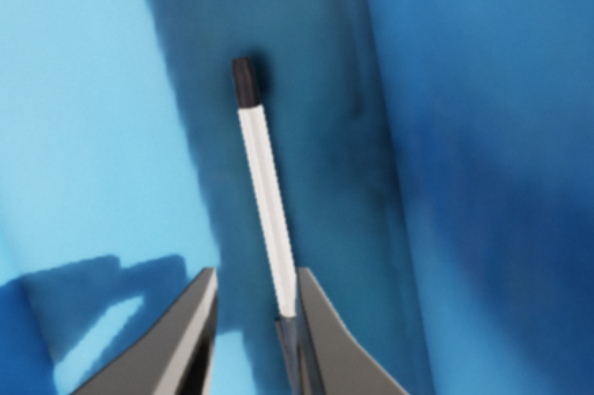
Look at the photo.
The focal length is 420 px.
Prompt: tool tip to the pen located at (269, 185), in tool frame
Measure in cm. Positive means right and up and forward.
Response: [0.3, 0.8, 3.7]

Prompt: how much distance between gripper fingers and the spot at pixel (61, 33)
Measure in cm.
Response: 9.8

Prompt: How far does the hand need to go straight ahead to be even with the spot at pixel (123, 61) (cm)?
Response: 5.1

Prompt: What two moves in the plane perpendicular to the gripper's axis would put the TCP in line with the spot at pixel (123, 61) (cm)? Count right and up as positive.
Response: [-4.5, 4.6]

